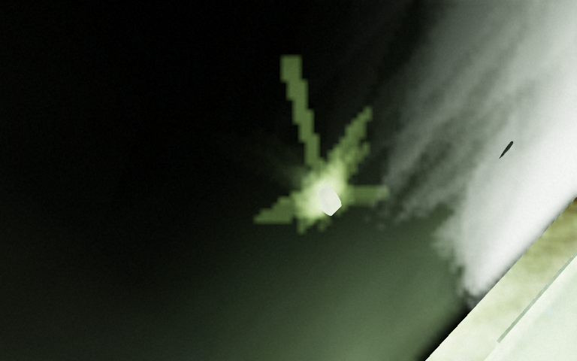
How much distance separates the camera from the point at (465, 204) (meters)?
0.464
Is it the case that the point at (22, 68) is closer to the camera than the point at (472, 328)? Write 1 for yes and 0 for no.
1
Let me check the distance from the point at (472, 328) to the point at (457, 320). Report lengths in meters.
0.145
need distance the point at (465, 204) to the point at (22, 68)
Report lengths in meters.
0.454
I'd like the distance from the camera to the point at (110, 262). Report lengths in meters.
0.153
Determine whether the point at (59, 53) is positioned farther from the camera than the point at (457, 320). Write 1 for yes and 0 for no.
0
what is distance of the point at (216, 285) to the camera
Report lengths in meters.
0.212
